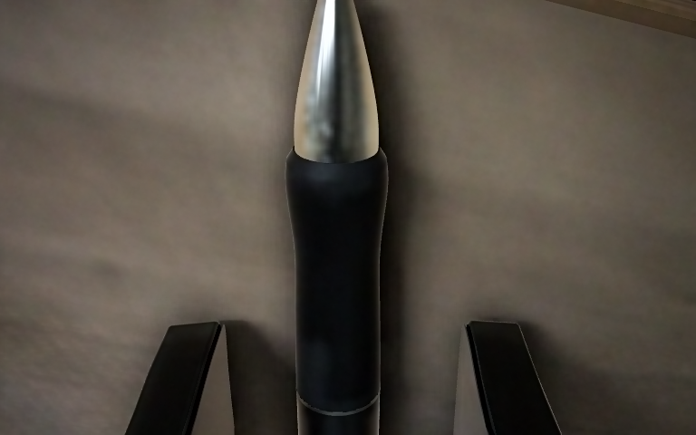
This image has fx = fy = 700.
Input: Find the distance between the black pen @ (343, 241) and the camera. Give it in millimetres. Digits only.
Output: 76
Input: Please report the distance between the lens and the spot at (302, 265). Give it in millimetres. Digits only.
Output: 80
Input: What's the distance from my viewpoint to the spot at (305, 289) (millimetres)? Digits only.
Output: 81
Input: Give me the direct distance from the spot at (302, 265) to the black pen @ (343, 241). Give it in millimetres. Digits only.
Output: 7
Input: How far apart, point to point, are the spot at (584, 120) and the spot at (643, 339) (millimetres)? Digits only.
Output: 34
Input: If I drew a straight line from the spot at (330, 89) to the spot at (540, 255), how long would it be (millimetres)? Digits only.
Output: 38
Input: Now determine: the spot at (643, 339) or the spot at (330, 89), which is farther from the camera?
Output: spot at (643, 339)
Input: How much distance lies between the spot at (692, 149) and the spot at (305, 289), point to point (millimetres)? Digits only.
Output: 49
